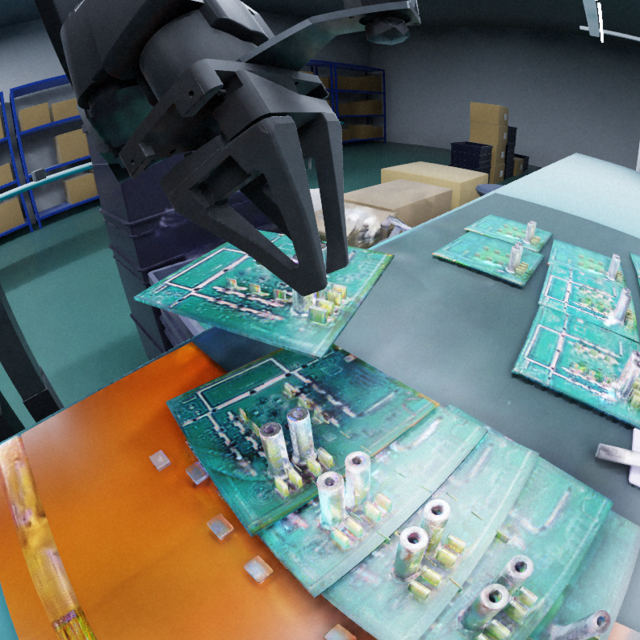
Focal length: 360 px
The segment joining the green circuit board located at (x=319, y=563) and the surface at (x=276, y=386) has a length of 12.3 cm.
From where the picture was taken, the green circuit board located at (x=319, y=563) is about 12.6 cm away.
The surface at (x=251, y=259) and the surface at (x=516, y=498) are 21.4 cm apart.
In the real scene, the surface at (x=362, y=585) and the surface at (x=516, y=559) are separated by 6.2 cm, point to point.
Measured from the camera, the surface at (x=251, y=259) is 23.9 cm away.
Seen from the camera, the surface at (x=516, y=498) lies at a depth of 14.4 cm.
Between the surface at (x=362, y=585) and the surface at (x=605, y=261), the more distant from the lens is the surface at (x=605, y=261).
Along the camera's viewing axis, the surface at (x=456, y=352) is 27.7 cm out.
